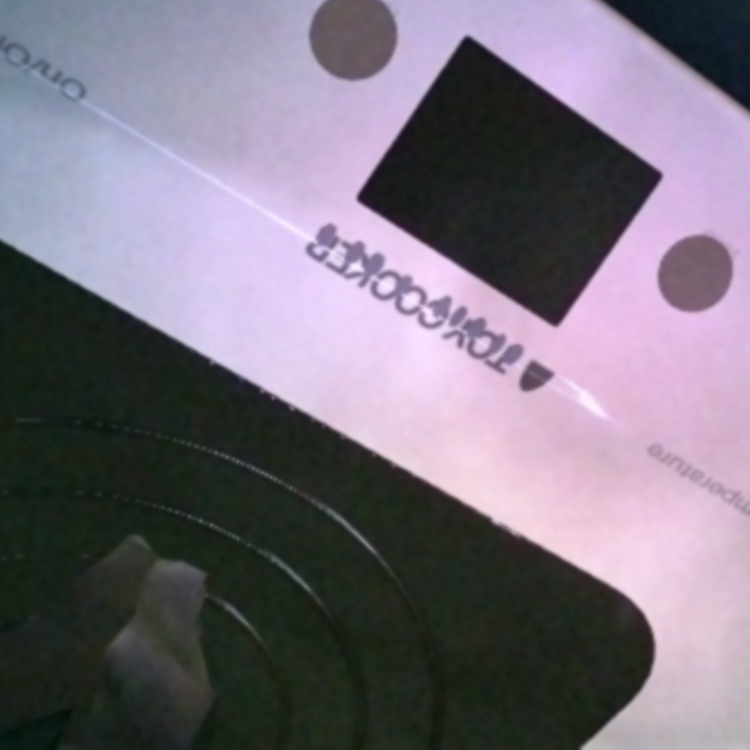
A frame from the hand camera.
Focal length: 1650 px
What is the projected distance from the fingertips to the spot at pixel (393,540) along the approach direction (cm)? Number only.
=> 4.5
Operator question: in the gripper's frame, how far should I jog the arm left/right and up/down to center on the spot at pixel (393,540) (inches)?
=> left 0.9 / down 1.2
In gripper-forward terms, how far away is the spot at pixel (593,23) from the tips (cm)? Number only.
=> 5.5
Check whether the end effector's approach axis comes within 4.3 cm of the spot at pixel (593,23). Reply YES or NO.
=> YES
